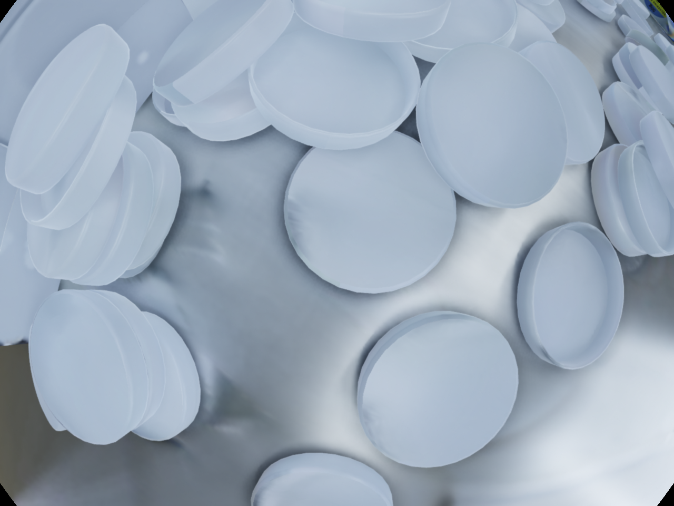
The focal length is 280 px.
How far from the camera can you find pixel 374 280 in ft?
0.250

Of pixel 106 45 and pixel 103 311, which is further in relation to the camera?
pixel 103 311

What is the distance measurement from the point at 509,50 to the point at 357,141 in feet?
0.190

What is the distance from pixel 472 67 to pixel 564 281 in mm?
79

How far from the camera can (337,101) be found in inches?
3.02

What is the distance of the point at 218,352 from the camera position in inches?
3.44

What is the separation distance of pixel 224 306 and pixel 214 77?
7.1 cm

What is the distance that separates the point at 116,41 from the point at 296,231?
75 mm

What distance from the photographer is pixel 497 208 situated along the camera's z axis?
0.086 m

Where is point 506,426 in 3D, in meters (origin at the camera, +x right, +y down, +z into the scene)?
(0.062, 0.064, 0.076)

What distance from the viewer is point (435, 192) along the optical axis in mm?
78

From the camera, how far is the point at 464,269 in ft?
0.278

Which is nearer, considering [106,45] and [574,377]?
[106,45]

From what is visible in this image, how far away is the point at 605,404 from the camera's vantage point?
7.1cm

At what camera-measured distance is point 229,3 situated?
0.061m

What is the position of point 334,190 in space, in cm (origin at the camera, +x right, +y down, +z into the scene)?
(-0.1, -1.8, 8.0)

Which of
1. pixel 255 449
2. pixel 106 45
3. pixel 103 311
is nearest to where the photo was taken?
pixel 106 45
